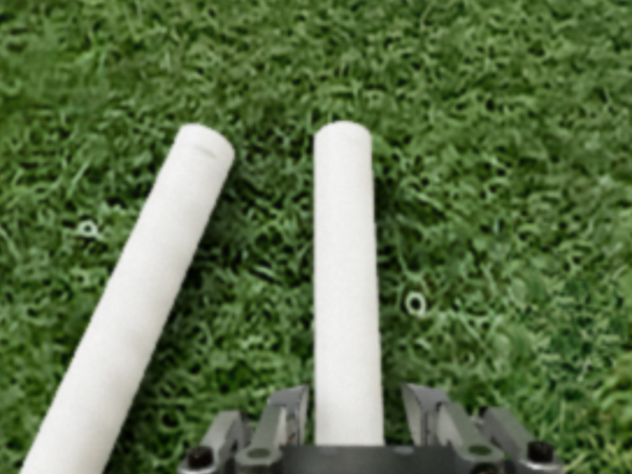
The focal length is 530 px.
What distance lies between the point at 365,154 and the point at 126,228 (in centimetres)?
13.0

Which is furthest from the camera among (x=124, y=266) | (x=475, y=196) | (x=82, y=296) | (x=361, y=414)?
(x=475, y=196)

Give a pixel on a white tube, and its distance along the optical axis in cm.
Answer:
(338,328), 22.6 cm

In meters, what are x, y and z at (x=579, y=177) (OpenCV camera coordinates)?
(0.145, -0.031, 0.291)

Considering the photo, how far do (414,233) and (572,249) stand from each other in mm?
83

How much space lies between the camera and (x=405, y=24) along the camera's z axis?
346mm

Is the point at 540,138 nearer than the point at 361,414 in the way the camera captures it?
No

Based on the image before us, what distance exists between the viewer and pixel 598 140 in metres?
0.301

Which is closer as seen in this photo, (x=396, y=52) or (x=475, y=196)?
(x=475, y=196)

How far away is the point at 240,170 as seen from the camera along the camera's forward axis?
0.986 feet

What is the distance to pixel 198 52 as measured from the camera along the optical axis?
1.114 feet

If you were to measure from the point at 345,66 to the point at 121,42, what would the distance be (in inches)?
5.26

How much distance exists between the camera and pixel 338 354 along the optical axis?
0.726 ft

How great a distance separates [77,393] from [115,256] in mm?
82

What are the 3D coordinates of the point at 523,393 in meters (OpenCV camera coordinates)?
(0.099, 0.075, 0.238)

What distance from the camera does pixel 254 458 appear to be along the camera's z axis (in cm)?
11.5

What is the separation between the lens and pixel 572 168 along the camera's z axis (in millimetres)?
293

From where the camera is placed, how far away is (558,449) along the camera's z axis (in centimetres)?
22.5
